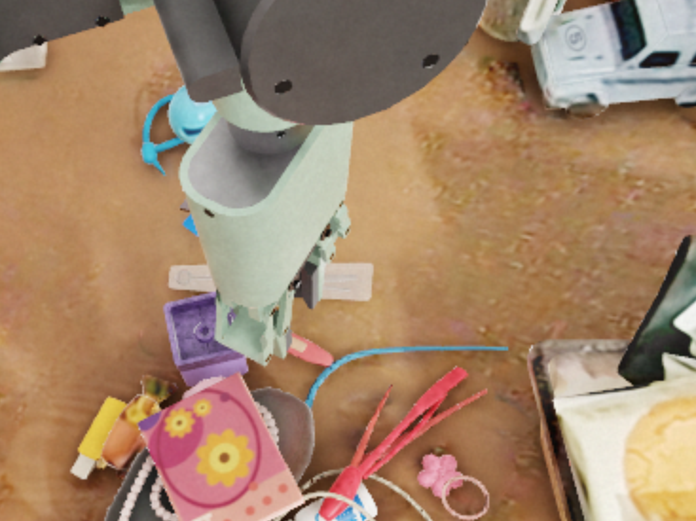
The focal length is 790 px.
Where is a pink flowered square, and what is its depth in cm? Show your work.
Position in the image: (228, 455)
Endpoints: (165, 490), (273, 436)
Size in pixels = √((273 - 165)² + (490 - 436)²) = 121 px
Actual size ≈ 6.8 cm
Depth = focal length · actual size / size in pixels = 790 · 6.8 / 121 = 44.4 cm
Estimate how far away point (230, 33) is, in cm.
16.6
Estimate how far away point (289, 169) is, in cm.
32.0
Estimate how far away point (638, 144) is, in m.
0.590
